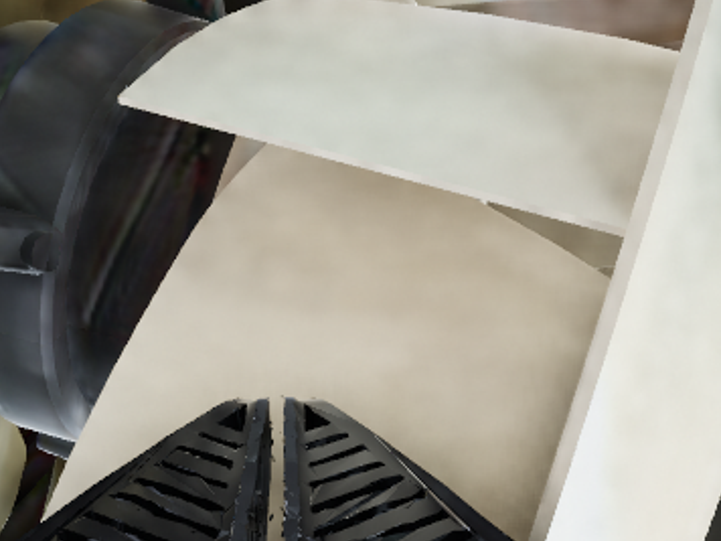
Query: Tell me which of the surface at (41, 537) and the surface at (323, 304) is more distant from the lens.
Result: the surface at (323, 304)
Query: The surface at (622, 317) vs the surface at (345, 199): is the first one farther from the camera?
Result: no
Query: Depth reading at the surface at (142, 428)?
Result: 0.111 meters
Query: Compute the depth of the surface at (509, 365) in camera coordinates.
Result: 0.114 meters
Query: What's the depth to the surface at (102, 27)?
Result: 0.186 meters
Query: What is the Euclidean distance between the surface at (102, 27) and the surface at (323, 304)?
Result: 0.102 meters
